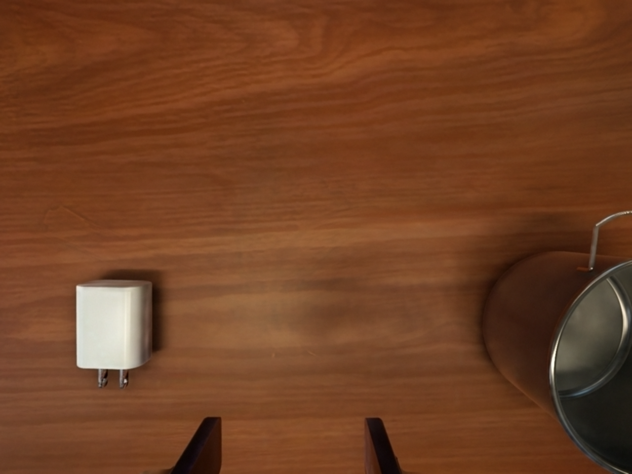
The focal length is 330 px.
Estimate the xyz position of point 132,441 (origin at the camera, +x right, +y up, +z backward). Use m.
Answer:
(-0.119, -0.133, -0.215)

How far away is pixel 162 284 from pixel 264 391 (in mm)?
94

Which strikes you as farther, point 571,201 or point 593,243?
point 571,201

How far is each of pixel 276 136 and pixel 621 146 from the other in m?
0.213

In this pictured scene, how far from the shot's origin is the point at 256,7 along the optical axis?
0.667 feet

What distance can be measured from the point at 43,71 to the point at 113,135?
0.058m

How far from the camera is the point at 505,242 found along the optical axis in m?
0.207

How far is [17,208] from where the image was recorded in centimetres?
21.0

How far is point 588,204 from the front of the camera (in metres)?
0.205

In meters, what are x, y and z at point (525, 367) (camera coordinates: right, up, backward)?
(0.104, -0.065, -0.164)

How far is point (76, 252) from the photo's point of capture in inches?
8.28

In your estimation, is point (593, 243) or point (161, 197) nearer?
point (593, 243)

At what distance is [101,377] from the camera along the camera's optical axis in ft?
0.644

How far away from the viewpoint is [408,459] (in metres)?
0.213

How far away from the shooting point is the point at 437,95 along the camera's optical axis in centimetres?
20.4

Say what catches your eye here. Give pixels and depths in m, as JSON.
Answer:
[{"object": "white charger", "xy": [115, 342], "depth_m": 0.188}]

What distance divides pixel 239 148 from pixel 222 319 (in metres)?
0.109
